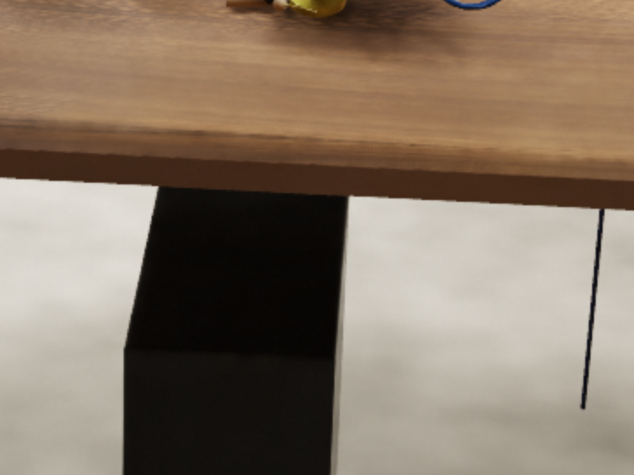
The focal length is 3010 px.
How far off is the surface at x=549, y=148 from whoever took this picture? 7.6 feet.
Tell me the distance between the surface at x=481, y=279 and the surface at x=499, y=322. 0.4 feet.
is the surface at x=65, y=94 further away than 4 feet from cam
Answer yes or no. Yes.
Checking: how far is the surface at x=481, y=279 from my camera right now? 12.3 feet.
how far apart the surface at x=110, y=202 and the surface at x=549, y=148 5.4 feet.
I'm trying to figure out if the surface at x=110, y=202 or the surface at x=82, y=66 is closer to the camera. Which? The surface at x=82, y=66.
